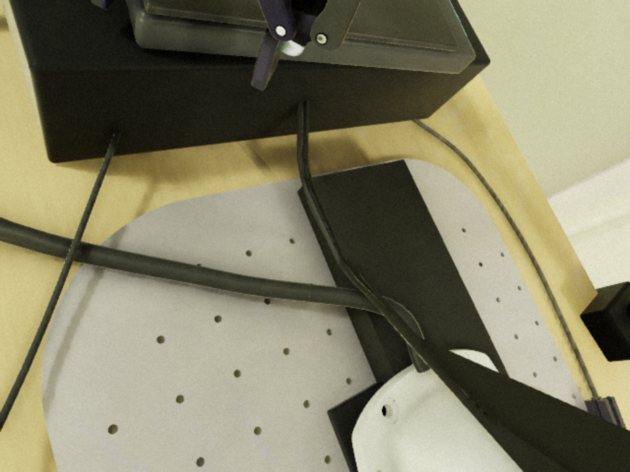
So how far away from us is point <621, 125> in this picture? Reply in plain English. The distance from the camera to point <621, 125> is 1050 mm.
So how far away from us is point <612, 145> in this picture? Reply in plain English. The distance from the camera to point <612, 145> is 1081 mm.
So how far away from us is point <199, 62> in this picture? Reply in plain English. The distance from the camera to point <199, 62> is 238 mm.
